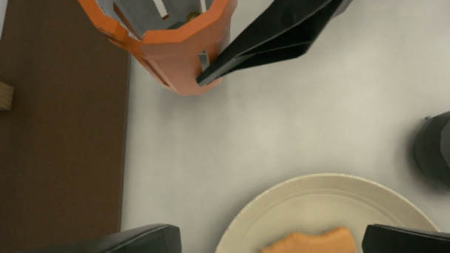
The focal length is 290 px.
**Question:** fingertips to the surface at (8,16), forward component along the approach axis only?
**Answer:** 26.3 cm

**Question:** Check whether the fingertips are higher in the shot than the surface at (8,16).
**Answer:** no

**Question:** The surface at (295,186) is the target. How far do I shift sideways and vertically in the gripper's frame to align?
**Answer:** 4.0 cm right, then 9.8 cm down

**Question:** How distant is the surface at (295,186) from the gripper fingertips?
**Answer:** 16.6 cm

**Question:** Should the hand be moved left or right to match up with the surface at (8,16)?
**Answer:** left

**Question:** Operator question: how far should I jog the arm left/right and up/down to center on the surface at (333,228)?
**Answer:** 7.5 cm right, then 13.4 cm down

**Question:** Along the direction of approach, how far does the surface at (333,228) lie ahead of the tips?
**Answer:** 11.5 cm

